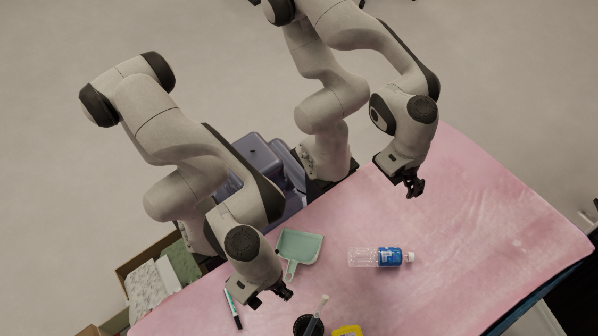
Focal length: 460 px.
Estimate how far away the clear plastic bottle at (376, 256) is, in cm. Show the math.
Actual size ≈ 19.6 cm
Edge pixels: (347, 257), (408, 256)
Size in the image = √((408 − 347)² + (257 − 256)²) = 61 px
Distance from the camera = focal length × actual size / size in the image = 460 × 19.6 / 61 = 147.8 cm
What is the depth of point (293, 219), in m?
1.609
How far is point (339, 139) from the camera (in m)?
1.472
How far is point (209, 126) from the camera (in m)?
0.961
